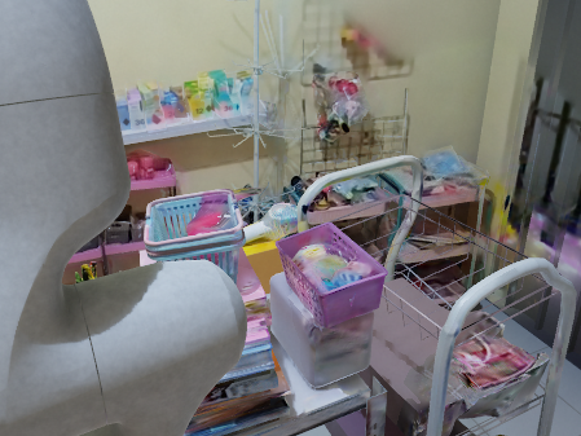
Prompt: Is the separation between the blue basket at (205, 245) and the camera under 40 cm? Answer in JSON.
Response: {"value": false}

Prompt: At what distance from the camera does the tub at (348, 339) appear in cm? A rough figure will do. Answer in JSON.
Response: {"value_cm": 85}

Prompt: The spot at pixel (174, 286) vs the spot at pixel (242, 289), which is nearer the lens? Answer in JSON.
Response: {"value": "spot at pixel (174, 286)"}

Prompt: Report the depth difference of the spot at pixel (357, 330) with respect to the spot at pixel (142, 387). In cm, please. A rough figure will do. Answer in JSON.
Response: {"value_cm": 45}

